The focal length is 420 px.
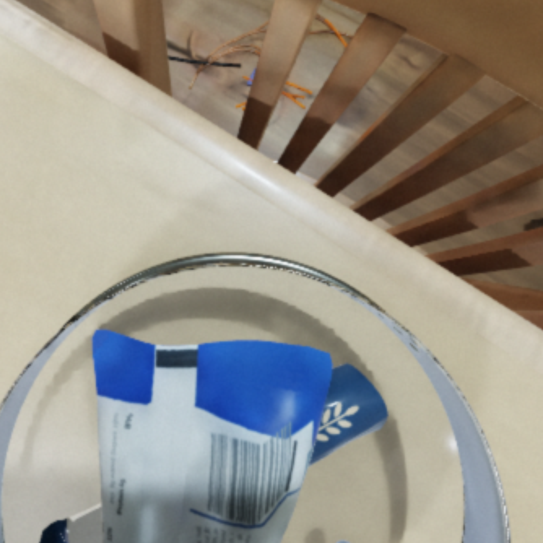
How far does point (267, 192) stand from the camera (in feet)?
0.81

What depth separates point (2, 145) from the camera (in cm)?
22.4

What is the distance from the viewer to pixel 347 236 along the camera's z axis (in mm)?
254

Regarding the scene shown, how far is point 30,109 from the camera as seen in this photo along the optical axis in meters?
0.23

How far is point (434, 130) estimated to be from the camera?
1065 millimetres

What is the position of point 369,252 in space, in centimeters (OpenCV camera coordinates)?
(5.3, -1.5, 25.6)

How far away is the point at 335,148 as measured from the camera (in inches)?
40.70

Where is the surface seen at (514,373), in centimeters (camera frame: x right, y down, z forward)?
(13.1, 5.1, 26.9)

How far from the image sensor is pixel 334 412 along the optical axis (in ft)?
0.63

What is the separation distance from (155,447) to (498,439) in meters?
0.21

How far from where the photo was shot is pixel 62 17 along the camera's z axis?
92.6 centimetres

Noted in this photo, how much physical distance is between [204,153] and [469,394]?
0.20 metres

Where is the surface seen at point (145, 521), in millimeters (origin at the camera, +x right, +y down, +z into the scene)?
(-38, 68, 126)

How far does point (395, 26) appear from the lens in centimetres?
20.4
